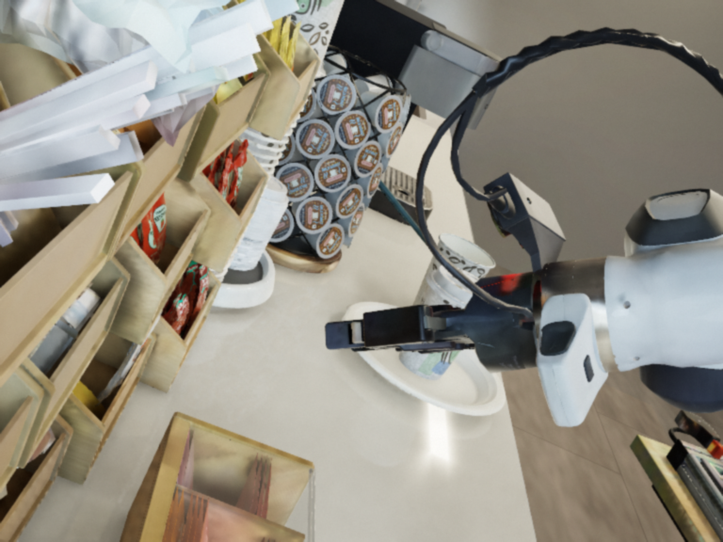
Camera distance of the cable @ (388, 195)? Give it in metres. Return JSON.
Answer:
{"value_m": 1.357}
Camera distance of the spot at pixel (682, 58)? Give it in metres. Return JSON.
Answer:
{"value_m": 0.615}
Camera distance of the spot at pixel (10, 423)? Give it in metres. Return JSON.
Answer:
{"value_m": 0.427}
